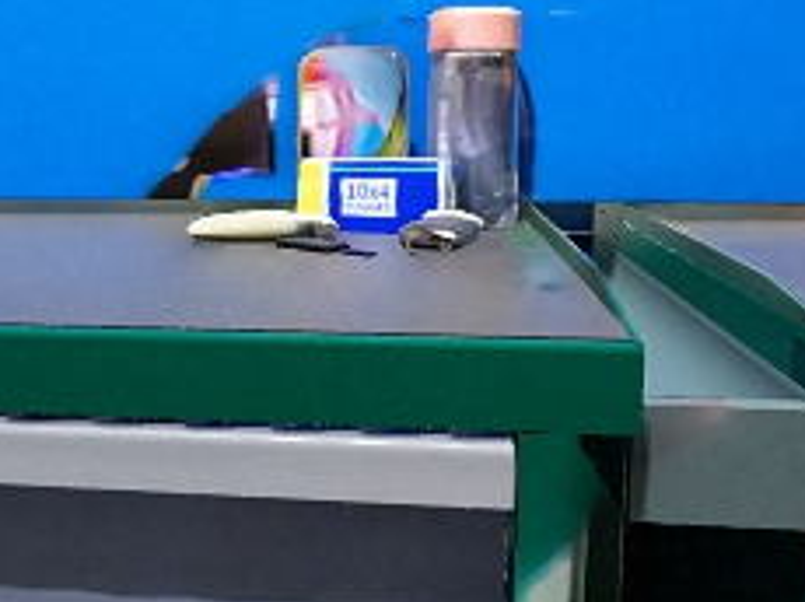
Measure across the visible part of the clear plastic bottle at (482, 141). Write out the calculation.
Actual size ≈ 6.3 cm
Edge pixels: (427, 141), (518, 141)
Apparent size = 518 - 427 = 91 px
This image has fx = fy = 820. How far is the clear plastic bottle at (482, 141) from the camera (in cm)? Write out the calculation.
Distance from the camera = focal length * actual size / apparent size = 820 * 6.3 / 91 = 56.8 cm
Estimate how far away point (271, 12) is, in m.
0.646
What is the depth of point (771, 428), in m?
0.313
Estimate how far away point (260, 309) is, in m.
0.355
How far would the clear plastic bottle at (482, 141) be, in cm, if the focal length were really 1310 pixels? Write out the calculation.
Distance from the camera = focal length * actual size / apparent size = 1310 * 6.3 / 91 = 90.7 cm
